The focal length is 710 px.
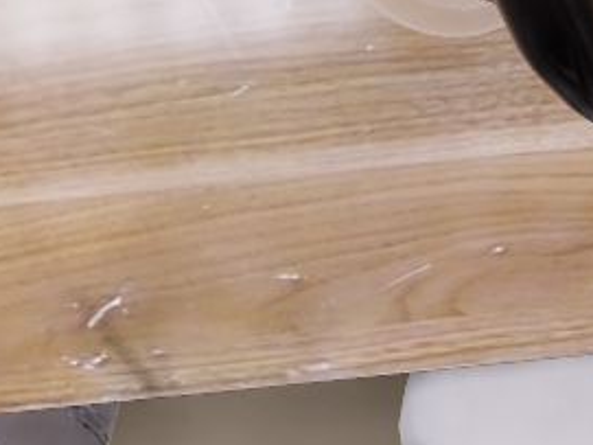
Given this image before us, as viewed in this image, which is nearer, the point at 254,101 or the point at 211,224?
the point at 254,101

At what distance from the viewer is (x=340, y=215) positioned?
0.30 meters

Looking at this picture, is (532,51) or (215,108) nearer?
(532,51)

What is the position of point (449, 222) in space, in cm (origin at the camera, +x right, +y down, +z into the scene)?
(6.5, 0.0, 30.1)

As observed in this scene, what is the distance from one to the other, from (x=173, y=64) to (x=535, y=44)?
0.599 feet

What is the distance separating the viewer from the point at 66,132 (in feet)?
0.91

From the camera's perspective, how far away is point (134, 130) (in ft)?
0.91

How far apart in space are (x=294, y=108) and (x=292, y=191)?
3.5cm

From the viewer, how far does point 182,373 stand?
1.087ft

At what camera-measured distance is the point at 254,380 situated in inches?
13.17

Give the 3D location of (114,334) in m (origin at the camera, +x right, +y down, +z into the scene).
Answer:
(-0.082, 0.050, 0.320)

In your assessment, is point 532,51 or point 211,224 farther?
point 211,224

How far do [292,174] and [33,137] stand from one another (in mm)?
102

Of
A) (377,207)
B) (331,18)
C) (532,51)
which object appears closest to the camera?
(532,51)

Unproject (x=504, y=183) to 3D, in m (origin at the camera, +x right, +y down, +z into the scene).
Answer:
(0.086, -0.016, 0.293)

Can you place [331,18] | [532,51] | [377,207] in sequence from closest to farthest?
[532,51]
[331,18]
[377,207]

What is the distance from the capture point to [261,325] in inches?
12.62

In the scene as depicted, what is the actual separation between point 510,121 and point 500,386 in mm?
369

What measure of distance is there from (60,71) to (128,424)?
1.31 metres

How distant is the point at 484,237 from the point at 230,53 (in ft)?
0.43

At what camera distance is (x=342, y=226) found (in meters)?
0.30

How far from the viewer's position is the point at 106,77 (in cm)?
26.8

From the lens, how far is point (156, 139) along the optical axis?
0.917 ft
